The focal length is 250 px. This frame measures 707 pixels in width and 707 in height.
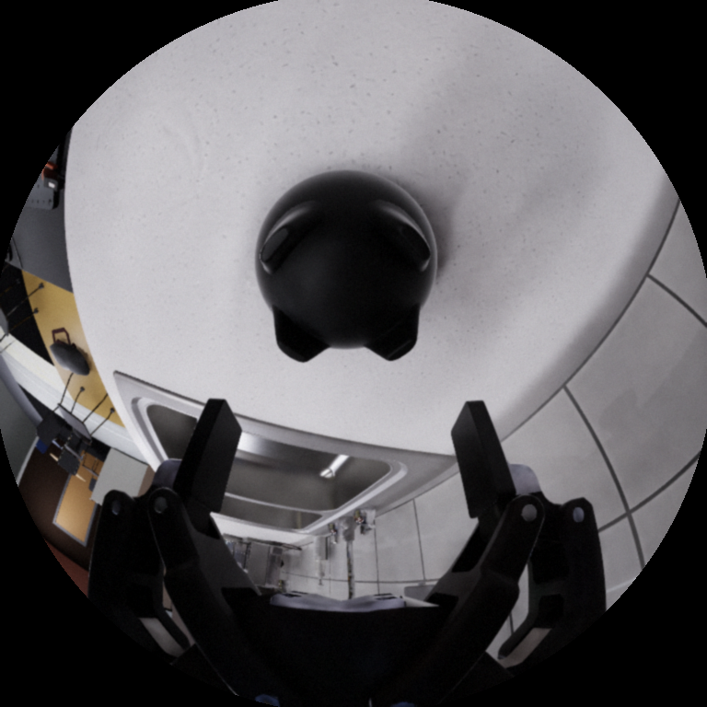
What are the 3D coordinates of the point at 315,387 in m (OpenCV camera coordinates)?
(-0.037, 0.033, 0.241)

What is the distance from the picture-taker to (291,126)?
101mm

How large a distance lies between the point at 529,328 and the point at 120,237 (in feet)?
1.253

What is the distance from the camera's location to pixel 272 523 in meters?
0.780

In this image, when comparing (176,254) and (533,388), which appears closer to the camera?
(176,254)

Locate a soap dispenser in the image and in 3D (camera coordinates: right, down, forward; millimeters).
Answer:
(322, 546), at (-122, 766, 777)

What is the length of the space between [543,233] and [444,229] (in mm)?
90

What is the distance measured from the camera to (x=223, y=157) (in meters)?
0.108

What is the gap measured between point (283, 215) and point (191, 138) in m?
0.101

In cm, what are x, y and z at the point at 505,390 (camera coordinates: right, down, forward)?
(18.3, 4.5, 25.8)

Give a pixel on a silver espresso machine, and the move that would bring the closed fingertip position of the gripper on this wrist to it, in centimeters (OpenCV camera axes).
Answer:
[256,559], offset (-54.7, 115.1, 89.8)

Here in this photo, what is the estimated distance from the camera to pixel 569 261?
0.153 metres

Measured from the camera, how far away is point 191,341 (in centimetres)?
19.9

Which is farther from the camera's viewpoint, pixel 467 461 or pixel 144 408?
pixel 144 408

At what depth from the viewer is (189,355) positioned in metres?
0.211

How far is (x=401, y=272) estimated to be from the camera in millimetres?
113

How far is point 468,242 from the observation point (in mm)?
152

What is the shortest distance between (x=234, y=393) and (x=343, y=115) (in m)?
0.265
